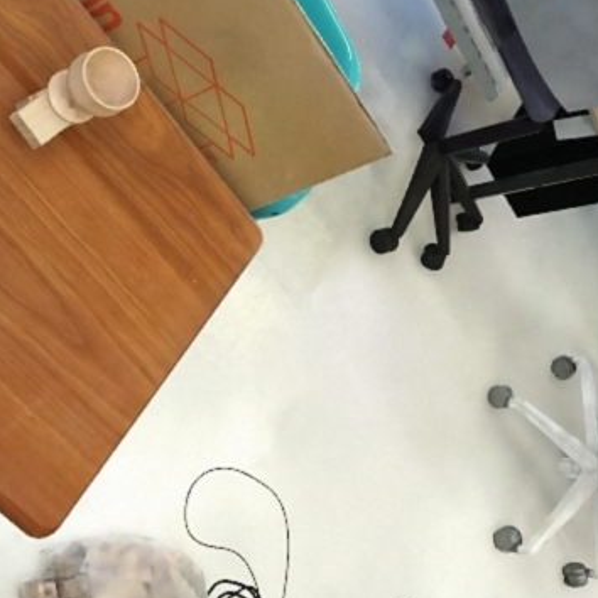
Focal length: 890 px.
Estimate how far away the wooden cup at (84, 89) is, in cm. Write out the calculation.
Physical size ≈ 7.1 cm
Opposite edges: (50, 107), (134, 66)
Size in the image = sqrt((134 - 50)^2 + (107 - 66)^2) = 93 px
Distance from the camera = focal length * physical size / size in the image = 890 * 7.1 / 93 = 67.9 cm
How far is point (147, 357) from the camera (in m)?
0.76
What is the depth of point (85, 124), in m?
0.75
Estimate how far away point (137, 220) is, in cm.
77.5
